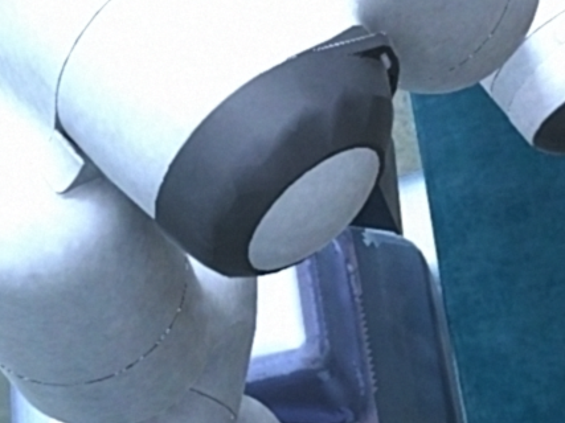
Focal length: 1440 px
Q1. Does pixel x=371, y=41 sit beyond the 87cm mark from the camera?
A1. No.

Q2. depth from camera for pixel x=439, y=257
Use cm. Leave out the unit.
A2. 125.9

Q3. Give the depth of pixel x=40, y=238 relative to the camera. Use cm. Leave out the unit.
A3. 60.5

